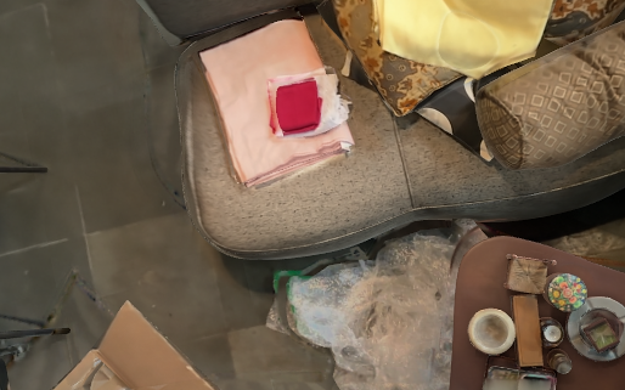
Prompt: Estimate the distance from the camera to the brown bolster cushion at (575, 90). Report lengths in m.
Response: 1.66

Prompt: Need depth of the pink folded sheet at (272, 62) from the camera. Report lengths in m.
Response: 1.99

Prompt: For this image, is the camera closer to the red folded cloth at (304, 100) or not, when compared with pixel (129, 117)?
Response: yes

